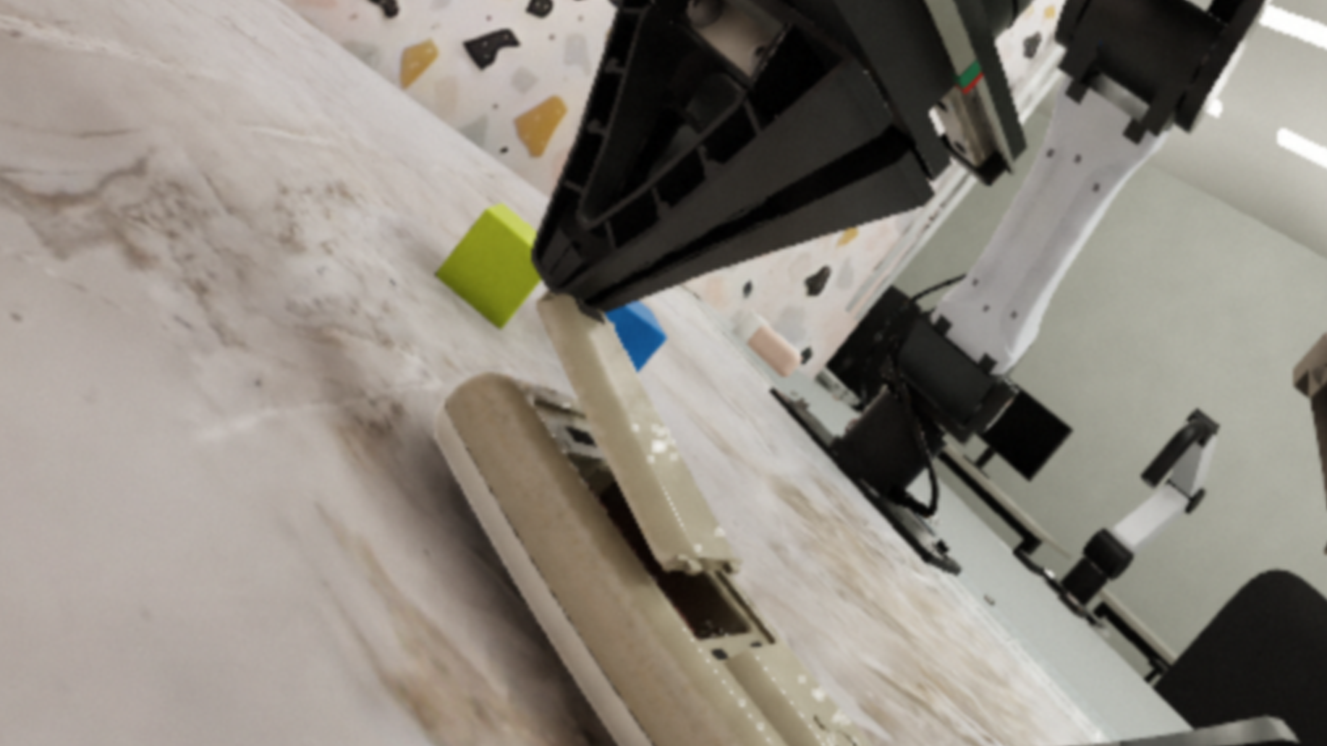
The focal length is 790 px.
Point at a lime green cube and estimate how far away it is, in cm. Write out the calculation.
Location: (495, 270)
Edges: (463, 235), (531, 291)
Size in pixels = sqrt((531 - 463)**2 + (291 - 235)**2) = 88 px
Real size ~ 2.9 cm
Depth = focal length * real size / size in pixels = 790 * 2.9 / 88 = 26.0 cm
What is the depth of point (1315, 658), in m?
1.260
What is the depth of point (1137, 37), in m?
0.346
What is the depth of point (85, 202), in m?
0.123
